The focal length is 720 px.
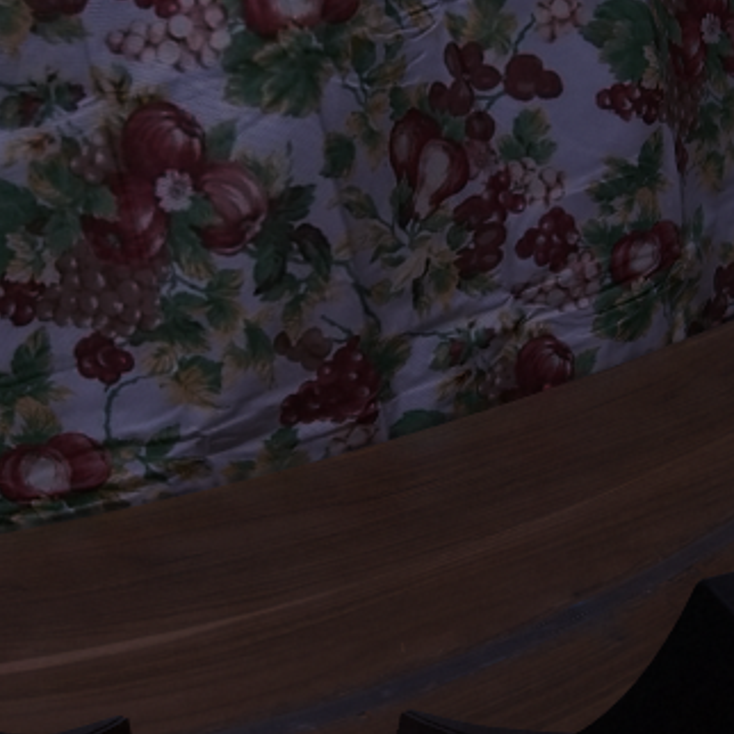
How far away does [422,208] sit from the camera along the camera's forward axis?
23.49 inches

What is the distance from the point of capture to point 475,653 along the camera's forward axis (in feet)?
1.304

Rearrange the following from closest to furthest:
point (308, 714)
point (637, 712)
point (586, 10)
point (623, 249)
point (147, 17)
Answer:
point (637, 712) < point (308, 714) < point (147, 17) < point (586, 10) < point (623, 249)

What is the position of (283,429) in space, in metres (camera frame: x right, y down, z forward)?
(-0.069, 0.053, 0.602)

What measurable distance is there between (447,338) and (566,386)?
13.5cm

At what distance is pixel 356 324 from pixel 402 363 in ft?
0.236

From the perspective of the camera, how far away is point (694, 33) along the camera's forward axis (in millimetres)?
639

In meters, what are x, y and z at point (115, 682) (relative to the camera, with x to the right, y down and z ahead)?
(-0.145, 0.198, 0.392)

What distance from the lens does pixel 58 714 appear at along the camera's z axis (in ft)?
1.200

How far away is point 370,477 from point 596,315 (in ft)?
0.919

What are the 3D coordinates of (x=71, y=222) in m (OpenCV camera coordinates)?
(-0.222, -0.108, 0.499)

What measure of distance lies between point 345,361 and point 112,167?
0.245 metres

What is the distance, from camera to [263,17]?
0.471 m

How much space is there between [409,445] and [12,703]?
1.252 ft

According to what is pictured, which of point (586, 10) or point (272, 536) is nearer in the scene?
point (272, 536)

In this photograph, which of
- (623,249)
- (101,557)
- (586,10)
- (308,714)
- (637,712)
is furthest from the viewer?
(623,249)

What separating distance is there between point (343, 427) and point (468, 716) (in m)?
0.309

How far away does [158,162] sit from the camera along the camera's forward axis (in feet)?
1.657

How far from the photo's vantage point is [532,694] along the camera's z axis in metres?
0.363

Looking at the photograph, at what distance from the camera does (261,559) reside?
50.1 cm

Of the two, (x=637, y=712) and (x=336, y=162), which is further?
(x=336, y=162)

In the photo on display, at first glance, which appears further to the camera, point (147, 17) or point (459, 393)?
point (459, 393)

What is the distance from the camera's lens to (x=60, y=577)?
0.489m
